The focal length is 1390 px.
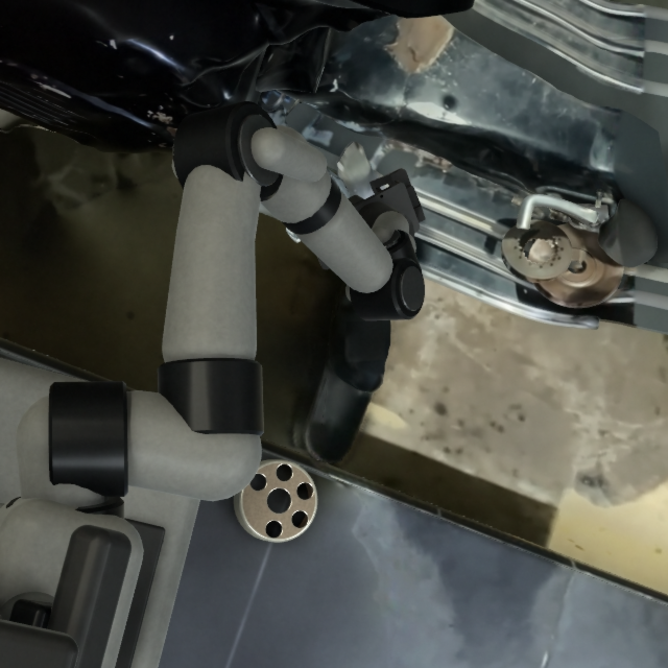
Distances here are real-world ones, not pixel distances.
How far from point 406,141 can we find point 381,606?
0.605 metres

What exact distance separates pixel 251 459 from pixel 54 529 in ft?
0.549

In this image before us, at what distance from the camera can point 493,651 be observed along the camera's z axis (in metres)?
1.858

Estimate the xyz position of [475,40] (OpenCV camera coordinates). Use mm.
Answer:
(186, -387, 1833)

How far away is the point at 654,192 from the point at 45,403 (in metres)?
0.896

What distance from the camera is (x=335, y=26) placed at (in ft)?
4.815

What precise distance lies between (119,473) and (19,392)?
0.430 metres

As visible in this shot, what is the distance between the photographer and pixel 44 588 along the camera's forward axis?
1.076 meters

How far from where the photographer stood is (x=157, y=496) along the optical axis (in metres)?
1.541

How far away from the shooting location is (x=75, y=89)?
1.444m

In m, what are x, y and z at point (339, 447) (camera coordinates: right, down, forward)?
(0.008, 0.161, 1.980)

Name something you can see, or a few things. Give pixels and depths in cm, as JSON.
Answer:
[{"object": "beige disc", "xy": [248, 500], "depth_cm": 174.0}, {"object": "toothed metal disc", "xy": [515, 240], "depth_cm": 179.7}, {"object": "dark grey rounded plate", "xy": [623, 245], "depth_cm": 174.4}, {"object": "grey metal bracket", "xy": [593, 213], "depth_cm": 173.4}]

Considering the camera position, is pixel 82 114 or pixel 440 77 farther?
pixel 440 77

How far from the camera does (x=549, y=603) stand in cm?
188.9

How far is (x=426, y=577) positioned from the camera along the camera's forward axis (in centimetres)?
183.7

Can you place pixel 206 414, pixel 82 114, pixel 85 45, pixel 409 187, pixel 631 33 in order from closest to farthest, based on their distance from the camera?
pixel 206 414 → pixel 85 45 → pixel 82 114 → pixel 409 187 → pixel 631 33

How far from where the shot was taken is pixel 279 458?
178.8 centimetres

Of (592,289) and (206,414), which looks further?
(592,289)
